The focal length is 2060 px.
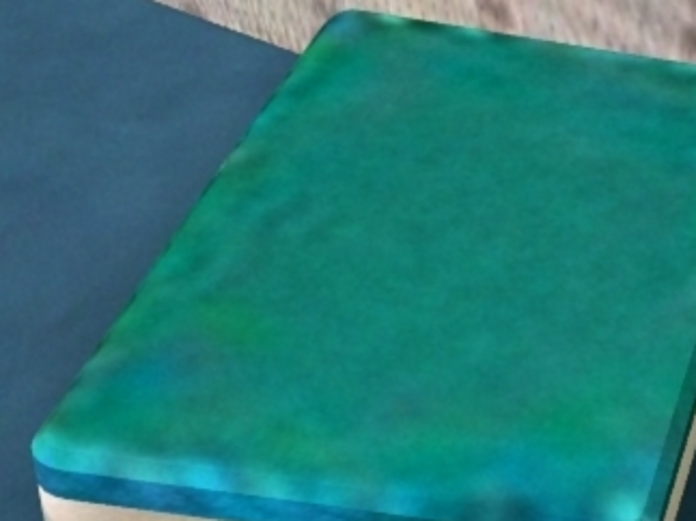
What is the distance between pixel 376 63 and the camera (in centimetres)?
27.4

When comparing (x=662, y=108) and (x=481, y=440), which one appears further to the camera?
(x=662, y=108)

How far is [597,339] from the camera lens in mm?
231

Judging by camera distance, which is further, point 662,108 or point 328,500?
point 662,108

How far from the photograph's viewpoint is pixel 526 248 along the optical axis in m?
0.243

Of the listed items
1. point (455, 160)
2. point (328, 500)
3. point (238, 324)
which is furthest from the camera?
point (455, 160)

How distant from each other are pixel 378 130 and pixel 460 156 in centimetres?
1.2

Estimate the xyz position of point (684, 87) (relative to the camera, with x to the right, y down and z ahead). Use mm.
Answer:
(43, -22, 268)

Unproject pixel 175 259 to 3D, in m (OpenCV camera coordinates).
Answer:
(-0.020, 0.000, 0.243)

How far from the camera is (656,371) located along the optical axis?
0.226 m

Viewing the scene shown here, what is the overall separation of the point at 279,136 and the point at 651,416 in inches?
2.61

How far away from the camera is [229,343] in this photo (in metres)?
0.231

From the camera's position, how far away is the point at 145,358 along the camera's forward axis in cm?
23.0

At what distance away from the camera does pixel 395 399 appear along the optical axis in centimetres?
22.4

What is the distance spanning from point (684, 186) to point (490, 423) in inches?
1.90

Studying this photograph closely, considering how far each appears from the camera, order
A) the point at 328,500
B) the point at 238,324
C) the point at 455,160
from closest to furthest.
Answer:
the point at 328,500, the point at 238,324, the point at 455,160

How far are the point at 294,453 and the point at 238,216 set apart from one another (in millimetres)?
42

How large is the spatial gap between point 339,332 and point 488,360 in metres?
0.017

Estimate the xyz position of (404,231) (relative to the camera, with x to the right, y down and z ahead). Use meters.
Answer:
(0.007, -0.003, 0.246)

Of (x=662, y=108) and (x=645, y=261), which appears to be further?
(x=662, y=108)

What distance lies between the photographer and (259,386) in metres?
0.226

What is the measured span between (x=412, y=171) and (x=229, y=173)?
23 mm

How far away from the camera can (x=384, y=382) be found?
0.226 m
